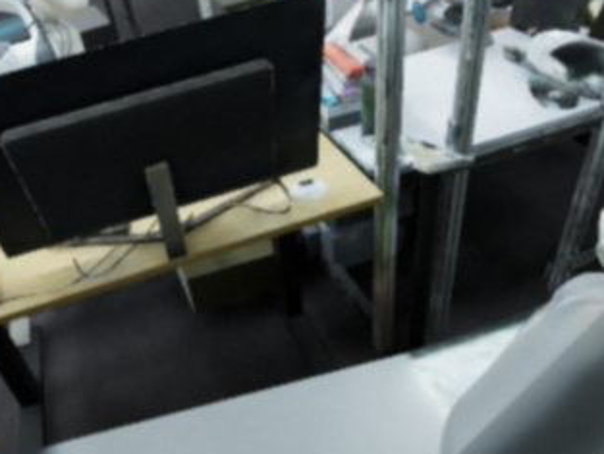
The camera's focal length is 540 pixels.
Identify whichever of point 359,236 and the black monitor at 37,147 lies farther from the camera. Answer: point 359,236
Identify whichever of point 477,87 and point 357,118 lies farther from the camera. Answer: point 357,118
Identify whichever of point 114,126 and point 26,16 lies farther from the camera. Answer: point 26,16
